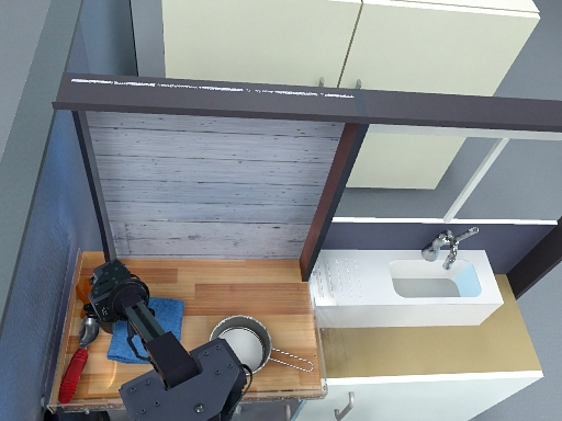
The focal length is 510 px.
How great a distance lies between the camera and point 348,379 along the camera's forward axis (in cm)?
91.4

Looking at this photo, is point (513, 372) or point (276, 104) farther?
point (513, 372)

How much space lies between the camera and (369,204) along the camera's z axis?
68.71 inches

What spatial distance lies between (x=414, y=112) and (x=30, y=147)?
54.9cm

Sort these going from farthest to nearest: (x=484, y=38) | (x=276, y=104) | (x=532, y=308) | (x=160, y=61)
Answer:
(x=160, y=61), (x=532, y=308), (x=484, y=38), (x=276, y=104)

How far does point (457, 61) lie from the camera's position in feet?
4.329

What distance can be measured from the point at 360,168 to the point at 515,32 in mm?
586

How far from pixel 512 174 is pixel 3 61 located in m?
1.952

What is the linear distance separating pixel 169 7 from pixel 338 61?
1.412 ft

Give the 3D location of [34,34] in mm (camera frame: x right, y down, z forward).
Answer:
(-973, -695, 2012)

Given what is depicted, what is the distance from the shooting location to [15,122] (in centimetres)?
77.5

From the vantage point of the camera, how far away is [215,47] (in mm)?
1224

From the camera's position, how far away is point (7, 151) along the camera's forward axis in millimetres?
740

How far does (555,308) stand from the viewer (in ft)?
5.262

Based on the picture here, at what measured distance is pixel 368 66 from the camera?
1308 millimetres

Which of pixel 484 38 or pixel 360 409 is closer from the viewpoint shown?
pixel 360 409

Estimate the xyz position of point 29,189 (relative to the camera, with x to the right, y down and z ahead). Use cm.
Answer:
(-35.0, -3.0, 70.8)
